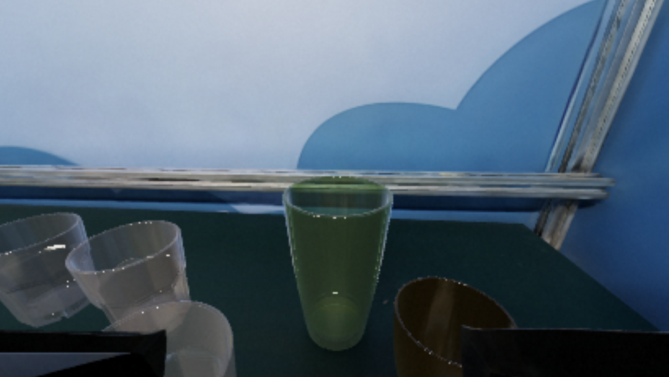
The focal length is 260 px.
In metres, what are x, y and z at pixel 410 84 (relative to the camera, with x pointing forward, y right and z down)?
(0.403, 0.108, -0.153)

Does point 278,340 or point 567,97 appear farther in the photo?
point 567,97

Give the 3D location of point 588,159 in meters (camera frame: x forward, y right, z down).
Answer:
(0.406, 0.366, -0.041)

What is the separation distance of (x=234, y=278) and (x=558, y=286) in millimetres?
383

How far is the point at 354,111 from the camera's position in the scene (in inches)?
16.37

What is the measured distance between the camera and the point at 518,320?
10.33 inches

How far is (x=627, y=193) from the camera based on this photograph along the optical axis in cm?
37.1

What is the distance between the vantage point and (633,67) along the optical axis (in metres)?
0.36

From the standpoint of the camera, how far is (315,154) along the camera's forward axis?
17.27 inches

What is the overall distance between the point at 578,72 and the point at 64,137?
2.697 feet

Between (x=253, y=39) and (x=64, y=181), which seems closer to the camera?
(x=253, y=39)

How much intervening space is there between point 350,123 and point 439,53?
0.16 metres

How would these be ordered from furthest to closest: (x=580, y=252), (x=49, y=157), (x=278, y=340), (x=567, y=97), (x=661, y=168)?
(x=49, y=157) → (x=580, y=252) → (x=567, y=97) → (x=661, y=168) → (x=278, y=340)

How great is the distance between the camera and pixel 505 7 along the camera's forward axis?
37.1cm

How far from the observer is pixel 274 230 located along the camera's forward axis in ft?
1.37

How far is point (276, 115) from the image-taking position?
0.42 m

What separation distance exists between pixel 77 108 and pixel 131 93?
4.28 inches

